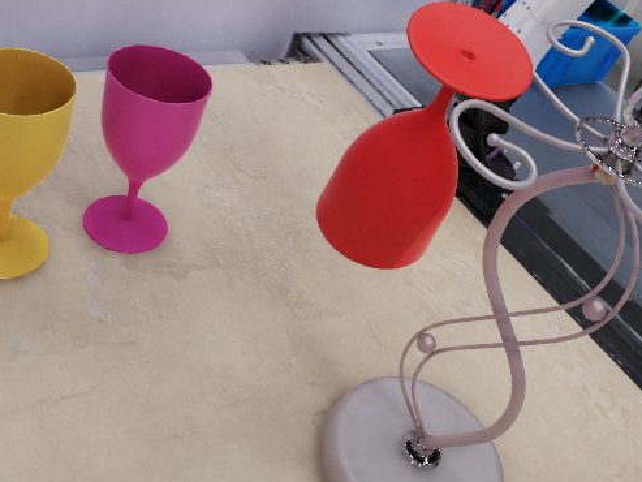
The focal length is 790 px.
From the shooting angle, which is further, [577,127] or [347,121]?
[347,121]

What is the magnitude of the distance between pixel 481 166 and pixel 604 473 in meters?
0.453

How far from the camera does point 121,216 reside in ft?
2.374

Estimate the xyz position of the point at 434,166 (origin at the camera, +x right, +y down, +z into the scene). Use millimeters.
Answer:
(69, -46, 475)

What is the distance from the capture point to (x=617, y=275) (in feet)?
3.017

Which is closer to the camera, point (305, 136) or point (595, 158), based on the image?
point (595, 158)

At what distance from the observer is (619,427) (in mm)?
739

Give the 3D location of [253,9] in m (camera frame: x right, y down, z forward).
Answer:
(-0.090, -0.309, 1.036)

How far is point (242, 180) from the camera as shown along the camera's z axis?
0.830 meters

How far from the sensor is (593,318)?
0.472 metres

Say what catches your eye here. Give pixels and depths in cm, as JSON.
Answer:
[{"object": "pink wine glass", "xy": [166, 116], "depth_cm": 60.6}, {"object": "red wine glass", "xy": [396, 224], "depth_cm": 49.6}]

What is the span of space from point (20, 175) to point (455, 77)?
0.334 meters

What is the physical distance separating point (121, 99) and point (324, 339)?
0.270m

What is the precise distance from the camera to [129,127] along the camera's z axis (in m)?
0.613

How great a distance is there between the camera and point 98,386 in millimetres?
602

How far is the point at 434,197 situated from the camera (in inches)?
19.14

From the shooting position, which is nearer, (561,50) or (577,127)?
(577,127)

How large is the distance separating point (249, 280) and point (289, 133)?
25.3cm
